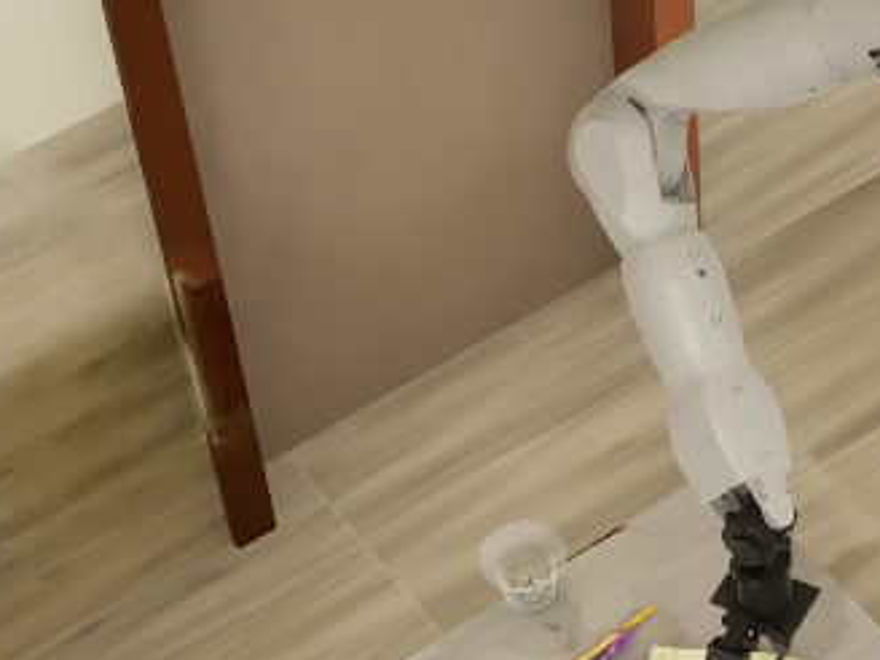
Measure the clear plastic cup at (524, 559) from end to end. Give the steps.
Physical size ≈ 9.6 cm
Edges: (496, 531), (555, 590)
Size in pixels = √((555 − 496)² + (590 − 531)²) = 83 px
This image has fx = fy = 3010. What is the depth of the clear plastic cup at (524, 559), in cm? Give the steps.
Distance from the camera = focal length × physical size ÷ size in pixels = 3010 × 9.6 ÷ 83 = 348.1 cm
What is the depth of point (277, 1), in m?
4.00
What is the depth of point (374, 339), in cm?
460.0
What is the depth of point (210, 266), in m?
4.09
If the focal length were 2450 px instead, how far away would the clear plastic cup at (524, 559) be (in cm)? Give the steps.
Distance from the camera = focal length × physical size ÷ size in pixels = 2450 × 9.6 ÷ 83 = 283.4 cm
